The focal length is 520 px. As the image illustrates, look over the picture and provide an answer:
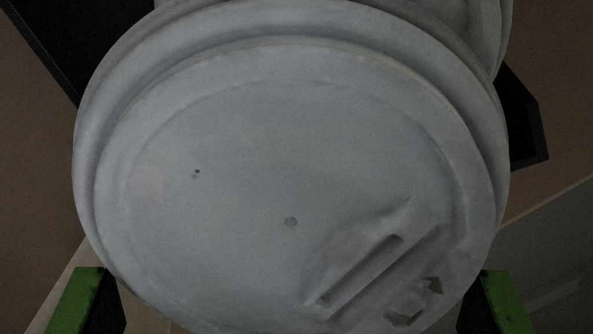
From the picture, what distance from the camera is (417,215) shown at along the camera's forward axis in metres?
0.10

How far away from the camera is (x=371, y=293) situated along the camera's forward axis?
0.11 m

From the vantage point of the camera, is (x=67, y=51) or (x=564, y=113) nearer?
(x=67, y=51)

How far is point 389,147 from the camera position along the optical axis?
0.309 feet

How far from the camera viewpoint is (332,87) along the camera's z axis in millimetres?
86

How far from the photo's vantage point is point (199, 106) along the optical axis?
3.47 inches

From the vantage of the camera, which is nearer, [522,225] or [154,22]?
[154,22]

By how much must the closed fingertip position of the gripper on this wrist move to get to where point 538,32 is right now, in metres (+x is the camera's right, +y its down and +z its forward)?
(0.127, -0.095, 0.137)

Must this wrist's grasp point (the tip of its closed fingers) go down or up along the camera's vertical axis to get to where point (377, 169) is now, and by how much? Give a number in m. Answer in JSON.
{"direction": "up", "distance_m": 0.024}

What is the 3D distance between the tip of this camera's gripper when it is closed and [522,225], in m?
1.55

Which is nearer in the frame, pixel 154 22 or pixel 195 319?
pixel 154 22

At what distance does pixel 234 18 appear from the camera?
0.274 feet

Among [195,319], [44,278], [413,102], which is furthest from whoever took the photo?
[44,278]

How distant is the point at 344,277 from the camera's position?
112mm

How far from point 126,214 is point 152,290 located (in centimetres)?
2.1

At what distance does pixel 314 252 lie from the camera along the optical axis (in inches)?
4.35

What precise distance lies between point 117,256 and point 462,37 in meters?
0.09

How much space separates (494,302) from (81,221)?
8.8 cm

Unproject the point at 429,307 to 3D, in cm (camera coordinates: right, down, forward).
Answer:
(2.8, 3.0, 11.1)

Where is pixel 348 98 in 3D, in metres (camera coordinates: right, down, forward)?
(0.009, -0.011, 0.088)

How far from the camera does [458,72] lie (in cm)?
8.9

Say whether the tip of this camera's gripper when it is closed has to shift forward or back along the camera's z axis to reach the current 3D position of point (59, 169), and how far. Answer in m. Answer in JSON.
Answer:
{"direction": "forward", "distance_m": 0.186}

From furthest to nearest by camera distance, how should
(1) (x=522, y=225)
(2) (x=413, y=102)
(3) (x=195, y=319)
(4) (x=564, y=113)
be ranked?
(1) (x=522, y=225), (4) (x=564, y=113), (3) (x=195, y=319), (2) (x=413, y=102)

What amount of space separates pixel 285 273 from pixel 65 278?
216 mm

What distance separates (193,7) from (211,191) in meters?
0.03

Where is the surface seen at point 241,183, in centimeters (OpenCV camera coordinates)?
(-1.1, 0.3, 10.0)

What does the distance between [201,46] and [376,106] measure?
0.03 meters
